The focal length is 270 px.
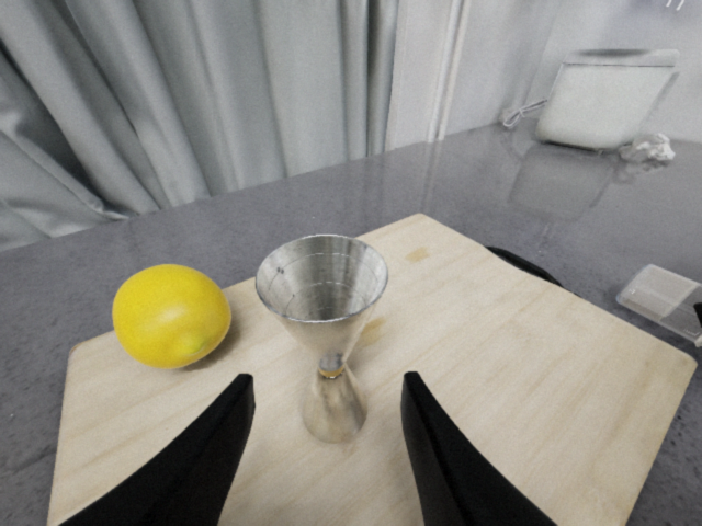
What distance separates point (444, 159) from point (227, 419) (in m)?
0.637

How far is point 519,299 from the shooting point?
238mm

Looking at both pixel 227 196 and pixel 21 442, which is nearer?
pixel 21 442

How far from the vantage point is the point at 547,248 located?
33.4 cm

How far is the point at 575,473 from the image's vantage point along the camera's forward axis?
14.1 centimetres

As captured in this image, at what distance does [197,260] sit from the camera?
313 mm

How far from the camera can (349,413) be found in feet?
0.477

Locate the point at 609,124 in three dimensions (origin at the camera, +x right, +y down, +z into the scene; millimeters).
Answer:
(573, -308, 588)

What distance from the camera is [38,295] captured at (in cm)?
26.9

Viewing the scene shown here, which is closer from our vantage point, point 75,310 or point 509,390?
point 509,390

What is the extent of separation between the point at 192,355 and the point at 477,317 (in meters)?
0.213

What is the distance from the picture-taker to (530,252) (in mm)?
327

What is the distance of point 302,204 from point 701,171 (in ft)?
2.662

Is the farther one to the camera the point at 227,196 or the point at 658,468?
the point at 227,196

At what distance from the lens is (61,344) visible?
0.736 ft

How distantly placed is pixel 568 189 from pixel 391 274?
432 millimetres

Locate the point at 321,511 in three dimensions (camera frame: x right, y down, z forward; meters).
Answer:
(-0.014, 0.121, 0.129)

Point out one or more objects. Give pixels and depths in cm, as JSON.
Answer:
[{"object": "white appliance", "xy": [581, 101], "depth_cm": 60.0}, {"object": "yellow lemon", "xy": [146, 322], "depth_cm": 15.1}, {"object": "silver metal jigger", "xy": [349, 275], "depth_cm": 11.8}]
